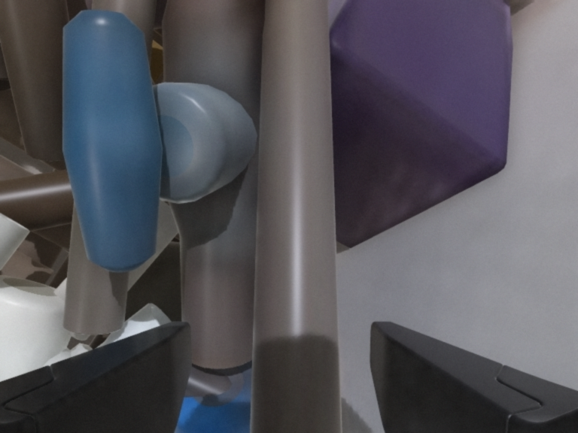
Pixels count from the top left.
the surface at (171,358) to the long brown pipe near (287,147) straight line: 6 centimeters.
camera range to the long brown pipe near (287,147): 11 centimeters.
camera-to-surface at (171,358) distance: 8 centimeters.
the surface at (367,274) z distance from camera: 19 centimeters.
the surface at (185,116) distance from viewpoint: 11 centimeters.
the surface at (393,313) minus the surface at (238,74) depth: 3 centimeters.
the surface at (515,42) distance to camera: 20 centimeters.
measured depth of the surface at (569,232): 12 centimeters.
